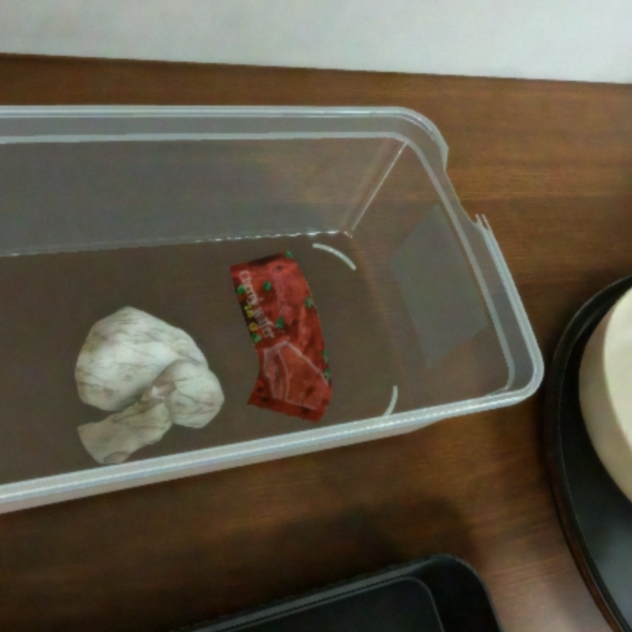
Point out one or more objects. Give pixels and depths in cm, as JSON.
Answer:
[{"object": "red crumpled wrapper", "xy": [274, 336], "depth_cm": 31.7}]

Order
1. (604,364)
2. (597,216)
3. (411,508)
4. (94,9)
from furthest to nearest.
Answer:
(597,216) > (94,9) > (604,364) > (411,508)

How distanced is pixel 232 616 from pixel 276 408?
0.12 metres

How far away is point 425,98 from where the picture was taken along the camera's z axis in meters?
0.51

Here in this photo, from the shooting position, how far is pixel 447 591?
27.6 centimetres

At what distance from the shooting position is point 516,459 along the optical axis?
1.154ft

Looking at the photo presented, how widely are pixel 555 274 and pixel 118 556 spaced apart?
15.26 inches

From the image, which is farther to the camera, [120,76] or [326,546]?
[120,76]

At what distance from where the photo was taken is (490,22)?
1.644ft

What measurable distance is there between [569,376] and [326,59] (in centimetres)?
33.3

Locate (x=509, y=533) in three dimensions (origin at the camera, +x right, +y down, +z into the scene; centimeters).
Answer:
(12.0, 13.7, 32.4)

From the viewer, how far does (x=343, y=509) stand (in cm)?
30.0

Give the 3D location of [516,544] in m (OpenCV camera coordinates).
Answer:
(0.124, 0.144, 0.322)

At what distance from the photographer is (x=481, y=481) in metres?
0.34

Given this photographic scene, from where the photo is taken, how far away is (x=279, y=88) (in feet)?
1.51

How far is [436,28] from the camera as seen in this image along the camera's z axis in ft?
1.61

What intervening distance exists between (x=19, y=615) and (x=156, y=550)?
7.0 cm

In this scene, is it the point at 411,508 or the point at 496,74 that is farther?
the point at 496,74
